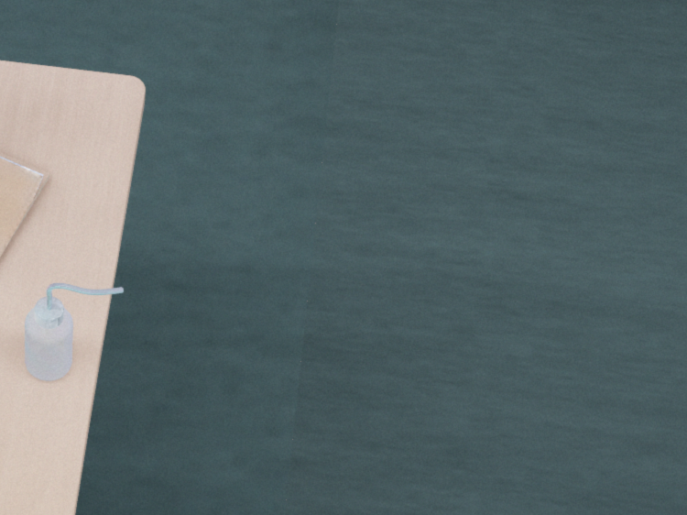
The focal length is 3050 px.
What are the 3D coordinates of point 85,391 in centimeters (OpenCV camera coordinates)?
(-28.0, 14.6, 330.1)

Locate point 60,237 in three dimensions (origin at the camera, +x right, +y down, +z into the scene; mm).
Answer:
(-317, -22, 3409)

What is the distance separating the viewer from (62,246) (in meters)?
3.404

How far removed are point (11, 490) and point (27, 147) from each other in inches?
17.64

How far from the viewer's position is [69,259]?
339.4cm

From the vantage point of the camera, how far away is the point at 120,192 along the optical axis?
3451 mm

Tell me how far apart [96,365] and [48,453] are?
0.123 metres

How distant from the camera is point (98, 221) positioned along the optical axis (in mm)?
3426

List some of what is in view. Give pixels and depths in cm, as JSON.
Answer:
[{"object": "translucent squeeze bottle", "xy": [57, 352], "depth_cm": 325.5}]

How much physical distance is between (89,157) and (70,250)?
0.428 ft

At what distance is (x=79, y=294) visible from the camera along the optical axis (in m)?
3.370

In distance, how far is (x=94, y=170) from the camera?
346.4cm

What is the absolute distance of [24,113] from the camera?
3.500 meters

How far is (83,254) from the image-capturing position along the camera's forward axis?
3.400m
